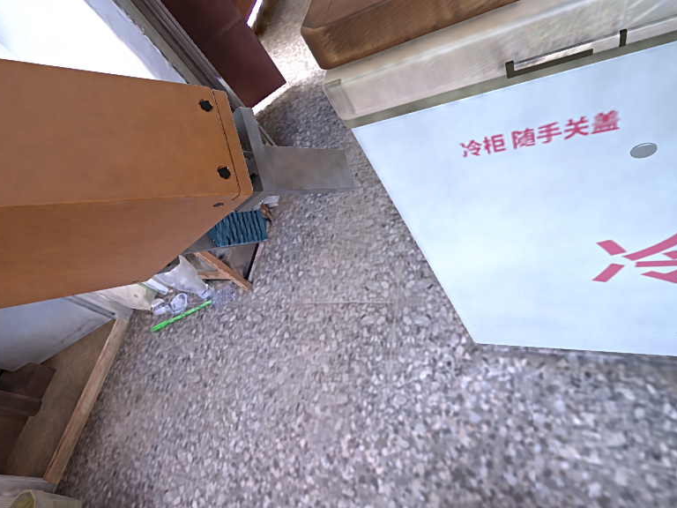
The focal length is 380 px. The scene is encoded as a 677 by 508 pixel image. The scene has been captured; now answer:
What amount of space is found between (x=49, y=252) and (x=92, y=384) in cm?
179.3

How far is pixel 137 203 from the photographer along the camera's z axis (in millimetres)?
113

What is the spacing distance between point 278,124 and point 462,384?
1.543 metres

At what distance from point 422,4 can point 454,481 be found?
92.2 centimetres

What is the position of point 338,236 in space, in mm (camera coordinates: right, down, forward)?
(-9, -62, 1396)

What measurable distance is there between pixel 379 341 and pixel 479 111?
2.763 feet

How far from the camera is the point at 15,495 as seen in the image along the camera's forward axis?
1.272m

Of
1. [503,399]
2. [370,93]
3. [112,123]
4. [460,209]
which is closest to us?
[112,123]

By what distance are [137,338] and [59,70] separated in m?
1.783

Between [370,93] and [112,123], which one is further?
[370,93]

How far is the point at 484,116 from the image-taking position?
37.9cm

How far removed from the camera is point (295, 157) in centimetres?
19.2

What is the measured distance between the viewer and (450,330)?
1.051m

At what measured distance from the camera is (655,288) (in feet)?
1.960

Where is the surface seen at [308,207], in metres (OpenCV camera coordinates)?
(-0.131, -0.188, 1.548)

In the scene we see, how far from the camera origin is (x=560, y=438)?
842 millimetres

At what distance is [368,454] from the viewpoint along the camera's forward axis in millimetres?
980

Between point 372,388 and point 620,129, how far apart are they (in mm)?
858

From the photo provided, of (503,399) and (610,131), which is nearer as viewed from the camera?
(610,131)

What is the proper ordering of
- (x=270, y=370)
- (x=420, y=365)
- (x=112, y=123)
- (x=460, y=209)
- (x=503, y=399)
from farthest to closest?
(x=270, y=370), (x=420, y=365), (x=503, y=399), (x=460, y=209), (x=112, y=123)

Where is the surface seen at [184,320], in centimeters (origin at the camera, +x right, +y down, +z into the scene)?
(-65.3, 28.2, 154.4)

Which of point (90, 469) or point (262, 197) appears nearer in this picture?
point (262, 197)

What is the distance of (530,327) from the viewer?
0.812m
